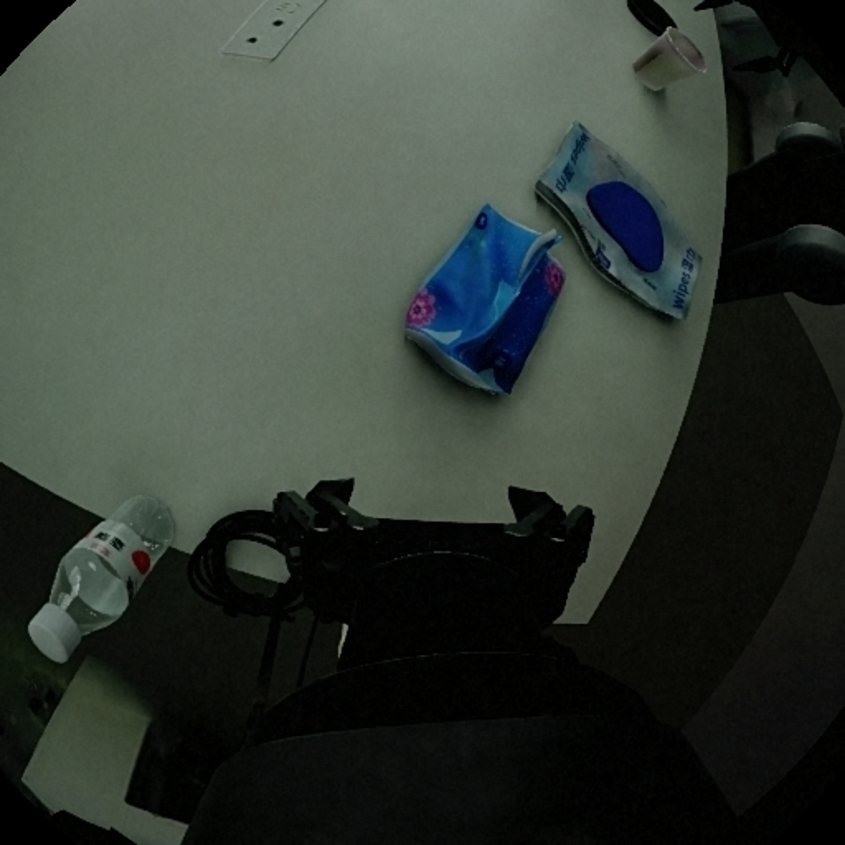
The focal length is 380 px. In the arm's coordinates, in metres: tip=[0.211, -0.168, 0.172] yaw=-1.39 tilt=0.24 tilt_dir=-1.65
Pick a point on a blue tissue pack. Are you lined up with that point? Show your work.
Blue tissue pack: pixel (482, 319)
Spot straight below the gripper: (405, 446)
Offset right in the picture ≈ 0.041 m
Offset up in the picture ≈ 0.106 m
Picture right, in the arm's axes = (cos(yaw), sin(yaw)) = (cos(-1.39), sin(-1.39)) = (0.180, -0.984)
Picture up, in the arm's axes = (-sin(yaw), cos(yaw)) = (0.984, 0.180)
Move = offset right × picture right + offset up × picture up = 0.041 × (0.180, -0.984) + 0.106 × (0.984, 0.180) = (0.112, -0.021) m
Target = tip + move = (0.211, -0.168) + (0.112, -0.021) = (0.323, -0.189) m
Distance to move = √(0.112² + (-0.021)²) = 0.114 m
Lined up (within 0.02 m)? 0.114 ≥ 0.02, so no
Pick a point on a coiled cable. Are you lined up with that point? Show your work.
Coiled cable: pixel (250, 603)
Spot straight below the gripper: (405, 446)
Offset right in the picture ≈ -0.144 m
Offset up in the picture ≈ -0.148 m
Picture right, in the arm's axes = (cos(yaw), sin(yaw)) = (cos(-1.39), sin(-1.39)) = (0.180, -0.984)
Picture up, in the arm's axes = (-sin(yaw), cos(yaw)) = (0.984, 0.180)
Move = offset right × picture right + offset up × picture up = -0.144 × (0.180, -0.984) + (-0.148) × (0.984, 0.180) = (-0.172, 0.115) m
Target = tip + move = (0.211, -0.168) + (-0.172, 0.115) = (0.039, -0.053) m
Distance to move = √((-0.172)² + 0.115²) = 0.207 m
Lined up (within 0.02 m)? 0.207 ≥ 0.02, so no
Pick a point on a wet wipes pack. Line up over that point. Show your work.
Wet wipes pack: pixel (614, 198)
Spot straight below the gripper: (405, 446)
Offset right in the picture ≈ 0.195 m
Offset up in the picture ≈ 0.256 m
Picture right, in the arm's axes = (cos(yaw), sin(yaw)) = (cos(-1.39), sin(-1.39)) = (0.180, -0.984)
Picture up, in the arm's axes = (-sin(yaw), cos(yaw)) = (0.984, 0.180)
Move = offset right × picture right + offset up × picture up = 0.195 × (0.180, -0.984) + 0.256 × (0.984, 0.180) = (0.287, -0.146) m
Target = tip + move = (0.211, -0.168) + (0.287, -0.146) = (0.498, -0.314) m
Distance to move = √(0.287² + (-0.146)²) = 0.322 m
Lined up to begin with (within 0.02 m)? 0.322 ≥ 0.02, so no
